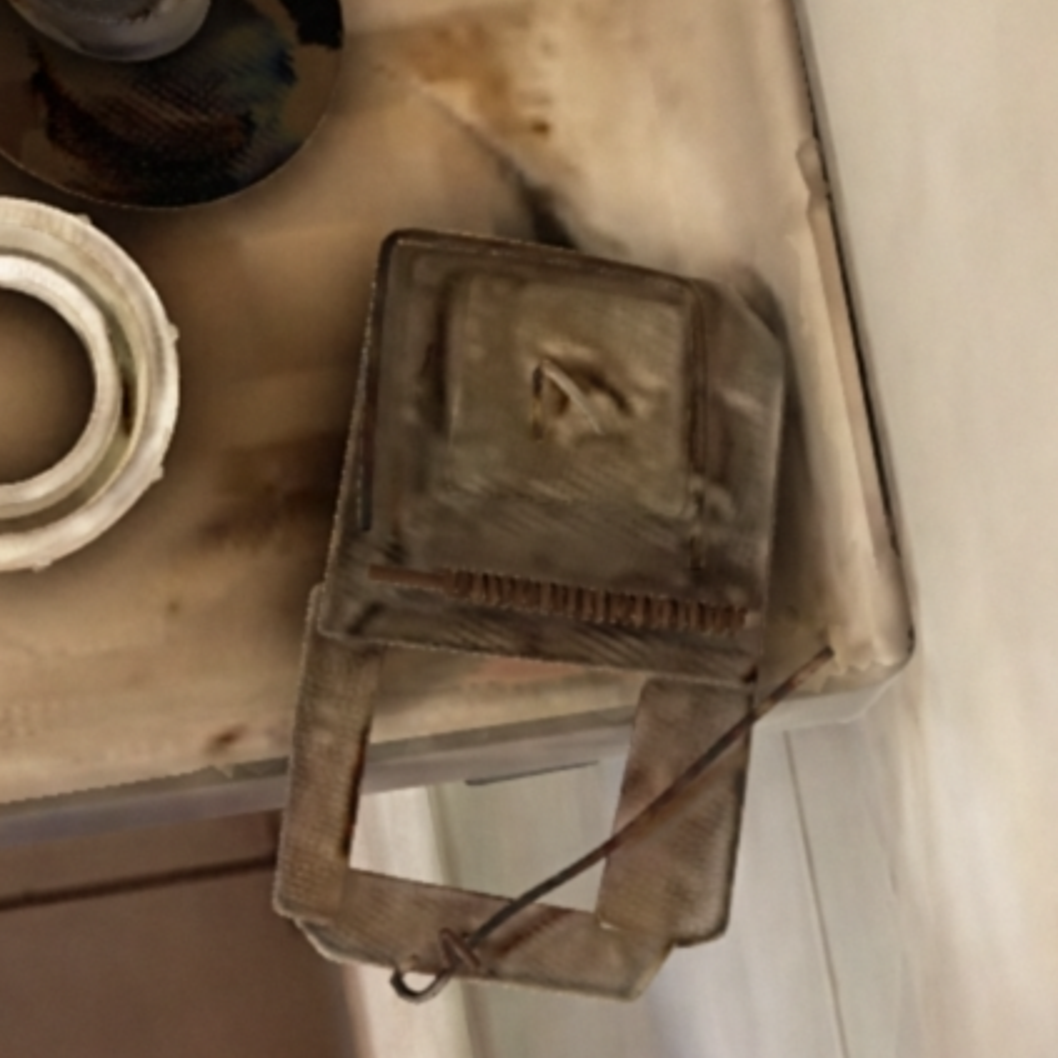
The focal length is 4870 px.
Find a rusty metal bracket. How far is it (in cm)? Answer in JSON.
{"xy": [498, 428], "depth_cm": 63.6}
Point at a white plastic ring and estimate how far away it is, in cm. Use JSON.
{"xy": [118, 356], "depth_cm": 64.9}
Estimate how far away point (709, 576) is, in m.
0.64
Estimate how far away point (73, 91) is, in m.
0.66
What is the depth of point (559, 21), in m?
0.67
